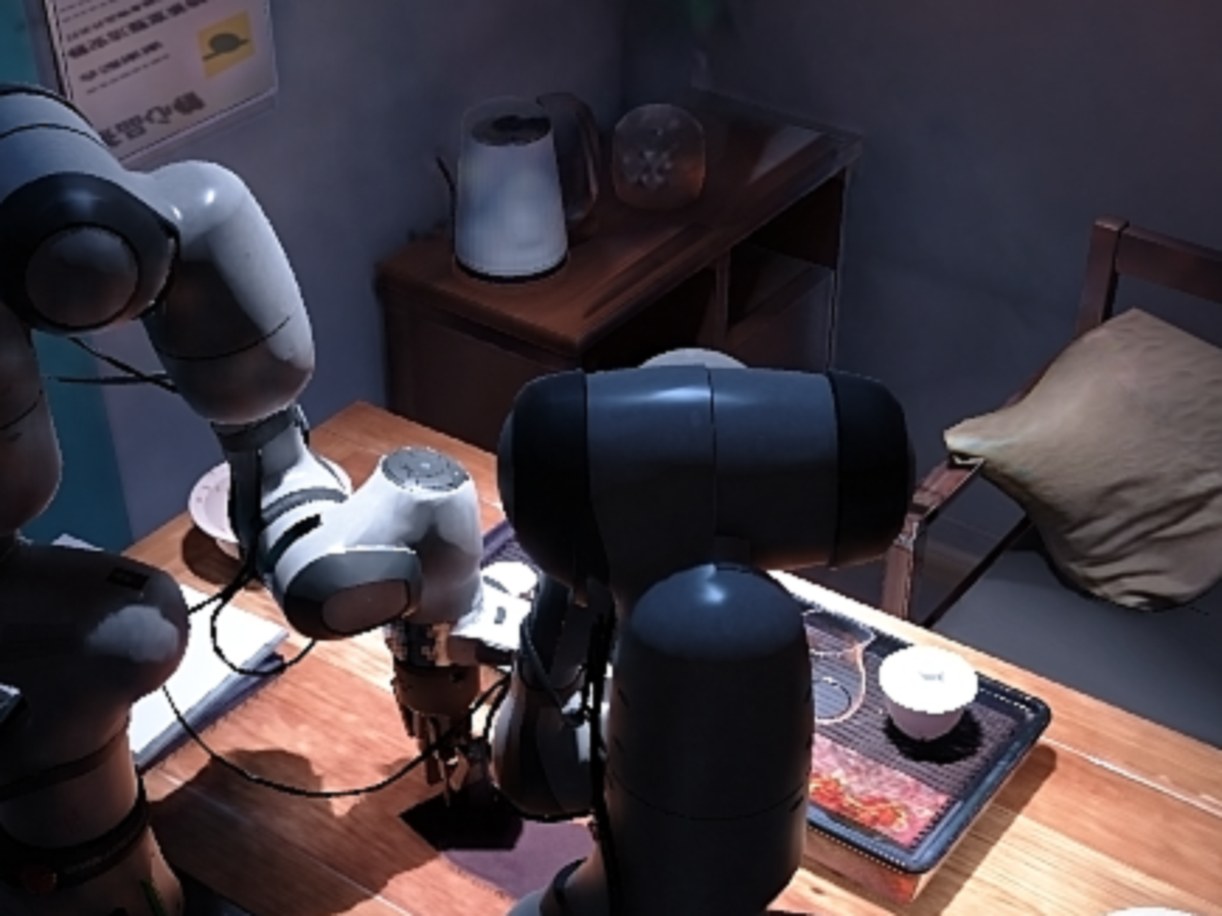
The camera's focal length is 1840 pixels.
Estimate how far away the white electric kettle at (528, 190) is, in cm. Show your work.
Physical size ≈ 22.9 cm
Edges: (528, 101), (528, 283)
Size in pixels = 283 − 101 = 182 px
Depth = focal length × physical size ÷ size in pixels = 1840 × 22.9 ÷ 182 = 231.5 cm
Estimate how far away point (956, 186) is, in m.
2.738
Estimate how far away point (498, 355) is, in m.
2.419
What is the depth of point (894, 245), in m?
2.858
